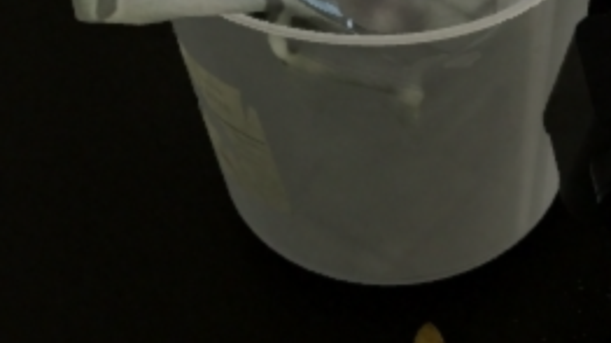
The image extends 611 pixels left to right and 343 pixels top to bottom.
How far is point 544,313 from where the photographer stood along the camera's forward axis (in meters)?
0.87

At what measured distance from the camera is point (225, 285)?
0.89m

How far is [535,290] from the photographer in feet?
2.87

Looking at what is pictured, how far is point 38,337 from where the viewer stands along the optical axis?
2.885 ft

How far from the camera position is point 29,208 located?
918mm

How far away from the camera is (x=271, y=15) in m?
0.79

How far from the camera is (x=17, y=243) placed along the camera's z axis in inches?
35.75

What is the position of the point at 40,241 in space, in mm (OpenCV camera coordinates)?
(-83, 22, 908)

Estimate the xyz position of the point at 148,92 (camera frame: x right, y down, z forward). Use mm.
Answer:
(-52, -26, 951)

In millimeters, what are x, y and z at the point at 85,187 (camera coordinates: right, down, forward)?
(-70, 5, 922)

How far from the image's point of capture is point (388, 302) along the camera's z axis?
87.6 cm

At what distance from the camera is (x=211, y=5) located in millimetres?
787
